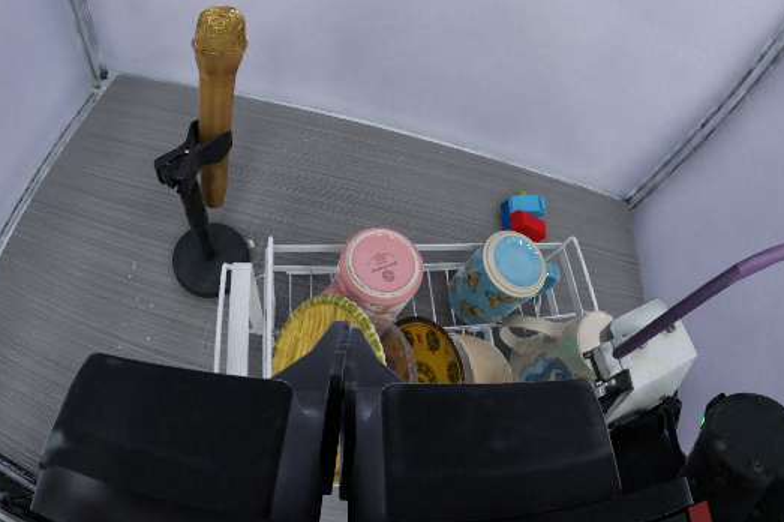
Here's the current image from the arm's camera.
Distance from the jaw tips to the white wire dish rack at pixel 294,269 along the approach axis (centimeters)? 26.1cm
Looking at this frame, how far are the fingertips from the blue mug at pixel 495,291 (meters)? 0.334m
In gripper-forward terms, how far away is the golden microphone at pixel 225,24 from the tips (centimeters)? 23.7cm
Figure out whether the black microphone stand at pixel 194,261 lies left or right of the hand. Left
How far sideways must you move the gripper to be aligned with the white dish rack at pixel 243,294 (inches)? 3.0in to the left
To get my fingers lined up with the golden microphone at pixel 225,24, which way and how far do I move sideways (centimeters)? 10.8cm to the left
